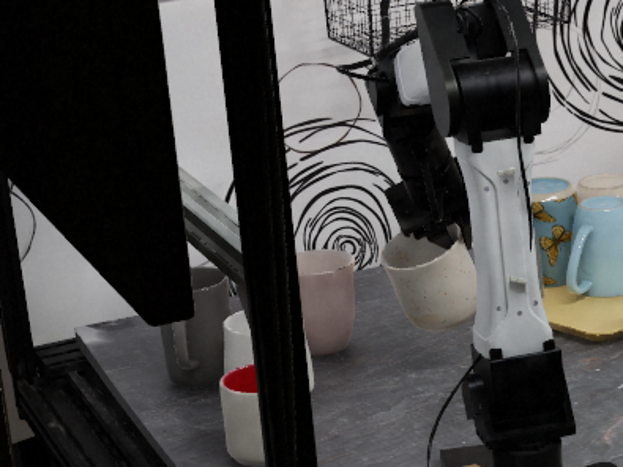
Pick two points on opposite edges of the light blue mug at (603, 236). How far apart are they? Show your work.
True size ≈ 12.4 cm
Endpoints: (603, 195), (603, 298)
Size in the image = 298 - 195 = 103 px
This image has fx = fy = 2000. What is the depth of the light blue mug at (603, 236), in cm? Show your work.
Distance = focal length × true size / size in the image = 2000 × 12.4 / 103 = 240.8 cm
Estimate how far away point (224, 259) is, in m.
1.420
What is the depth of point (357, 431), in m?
2.049
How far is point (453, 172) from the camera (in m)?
2.052
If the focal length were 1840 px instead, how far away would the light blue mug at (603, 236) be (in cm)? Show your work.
Distance = focal length × true size / size in the image = 1840 × 12.4 / 103 = 221.5 cm
